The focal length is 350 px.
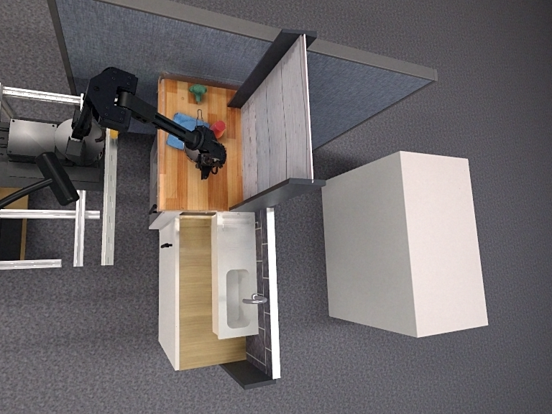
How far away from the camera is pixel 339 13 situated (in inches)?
85.92

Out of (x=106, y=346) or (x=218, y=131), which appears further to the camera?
(x=106, y=346)

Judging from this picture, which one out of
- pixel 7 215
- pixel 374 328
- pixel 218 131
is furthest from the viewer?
pixel 374 328

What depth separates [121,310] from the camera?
4.724 ft

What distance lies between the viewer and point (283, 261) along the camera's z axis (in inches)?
69.84

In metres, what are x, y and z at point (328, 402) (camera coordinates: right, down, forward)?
(0.266, 0.988, 1.762)

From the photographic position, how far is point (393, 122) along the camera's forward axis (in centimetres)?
223.5

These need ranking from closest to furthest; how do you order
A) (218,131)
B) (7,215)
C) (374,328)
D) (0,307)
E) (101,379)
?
(7,215)
(218,131)
(0,307)
(101,379)
(374,328)

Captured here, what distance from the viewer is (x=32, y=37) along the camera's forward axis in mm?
1453

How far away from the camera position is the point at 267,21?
1.950 meters

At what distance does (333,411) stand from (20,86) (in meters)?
2.042

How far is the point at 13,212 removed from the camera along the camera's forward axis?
861 millimetres

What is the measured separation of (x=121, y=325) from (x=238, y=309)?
61.2 cm

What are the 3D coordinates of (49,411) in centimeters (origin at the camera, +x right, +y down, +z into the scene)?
(-83.7, 75.7, 129.4)

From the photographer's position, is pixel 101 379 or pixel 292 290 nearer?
pixel 101 379

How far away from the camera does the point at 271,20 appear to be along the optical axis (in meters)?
1.961

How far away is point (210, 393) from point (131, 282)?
60.2cm

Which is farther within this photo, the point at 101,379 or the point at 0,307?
the point at 101,379

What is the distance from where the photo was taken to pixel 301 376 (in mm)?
1722

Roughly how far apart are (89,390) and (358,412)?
129.5 centimetres

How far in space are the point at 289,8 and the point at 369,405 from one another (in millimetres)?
2247

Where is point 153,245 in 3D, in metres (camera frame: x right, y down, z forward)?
(-0.536, 0.168, 1.528)

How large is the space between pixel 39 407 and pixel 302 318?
44.37 inches
